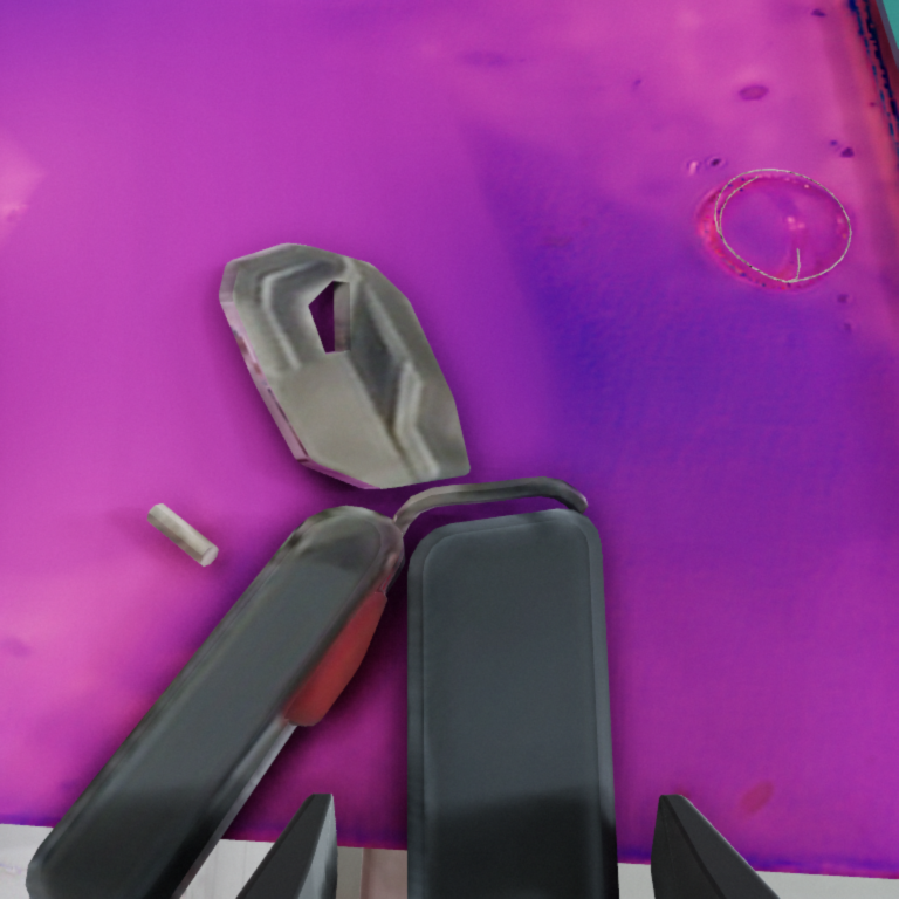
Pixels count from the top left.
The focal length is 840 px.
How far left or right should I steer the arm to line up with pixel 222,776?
left: 0.038 meters
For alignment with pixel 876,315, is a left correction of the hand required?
no
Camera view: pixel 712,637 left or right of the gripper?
right
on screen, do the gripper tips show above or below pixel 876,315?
below
